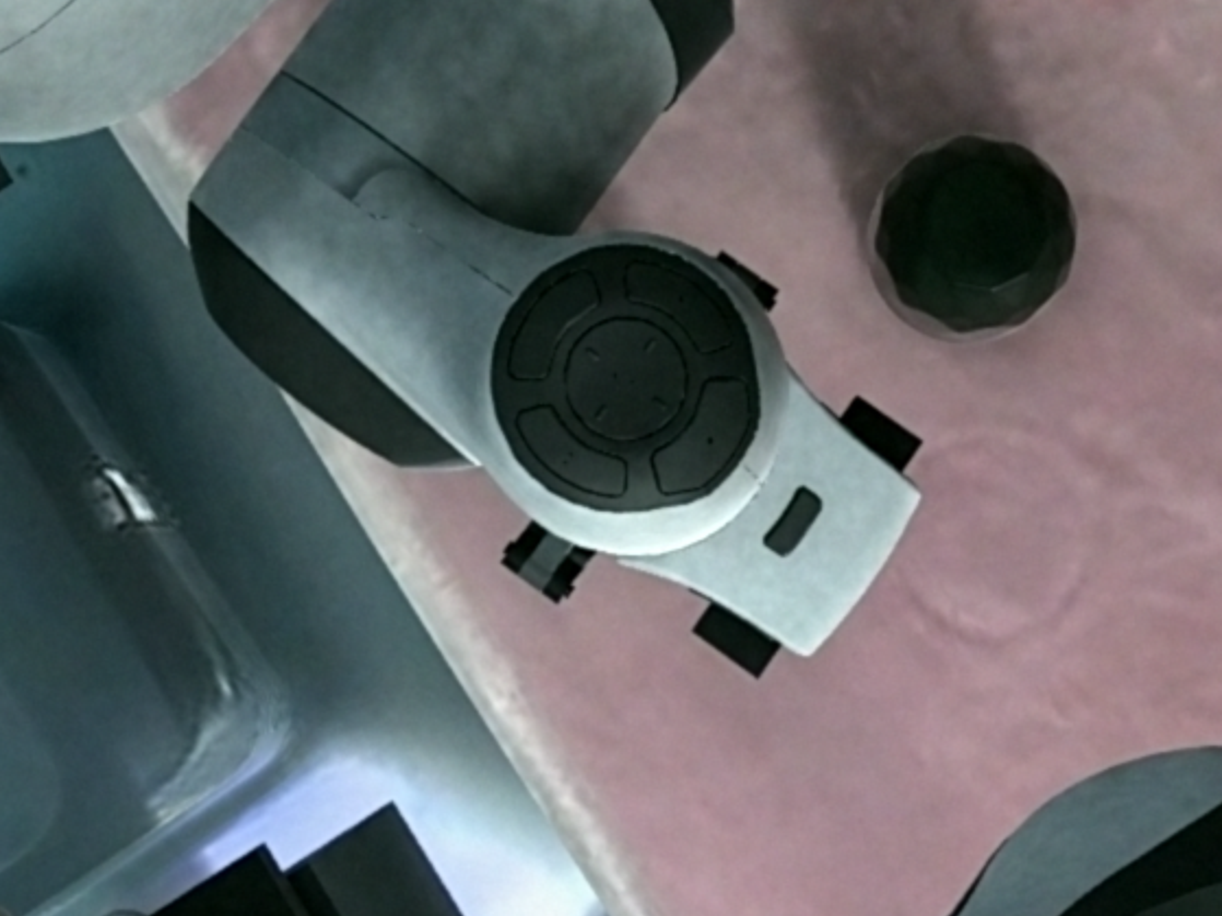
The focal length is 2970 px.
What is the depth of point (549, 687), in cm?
111.2
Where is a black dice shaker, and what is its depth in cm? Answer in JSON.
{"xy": [952, 219], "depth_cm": 106.0}
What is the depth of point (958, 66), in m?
1.139
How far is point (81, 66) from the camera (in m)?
0.614
